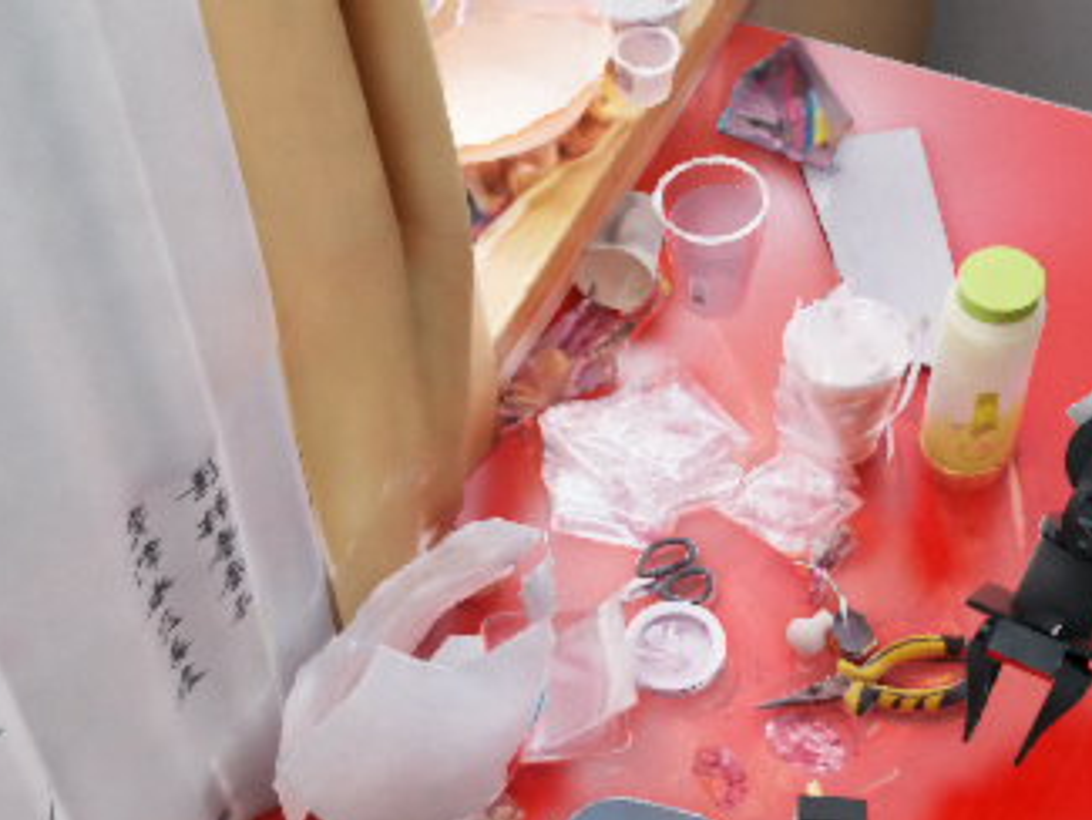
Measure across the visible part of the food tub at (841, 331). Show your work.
True size ≈ 14.3 cm
Edge pixels: (789, 459), (879, 302)
Size in the image = √((879 - 789)² + (459 - 302)²) = 181 px
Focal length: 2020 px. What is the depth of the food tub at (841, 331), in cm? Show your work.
Distance = focal length × true size / size in the image = 2020 × 14.3 / 181 = 159.6 cm
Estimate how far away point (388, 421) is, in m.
1.437
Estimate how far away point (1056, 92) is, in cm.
269.7
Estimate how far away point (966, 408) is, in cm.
154.1
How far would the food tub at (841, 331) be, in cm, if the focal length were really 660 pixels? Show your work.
Distance = focal length × true size / size in the image = 660 × 14.3 / 181 = 52.1 cm
